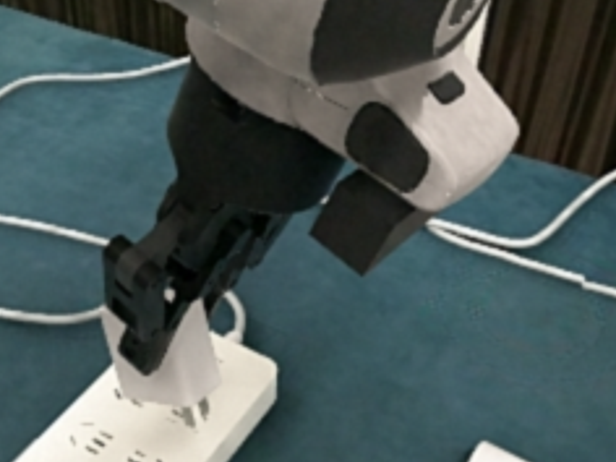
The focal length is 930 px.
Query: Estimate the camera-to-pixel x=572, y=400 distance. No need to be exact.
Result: 62 centimeters.
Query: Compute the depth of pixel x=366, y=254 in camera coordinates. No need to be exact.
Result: 32 centimeters.
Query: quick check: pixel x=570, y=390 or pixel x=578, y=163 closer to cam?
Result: Pixel x=570, y=390.
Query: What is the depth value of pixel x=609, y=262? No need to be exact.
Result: 74 centimeters.
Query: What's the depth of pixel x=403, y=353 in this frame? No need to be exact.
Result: 65 centimeters.
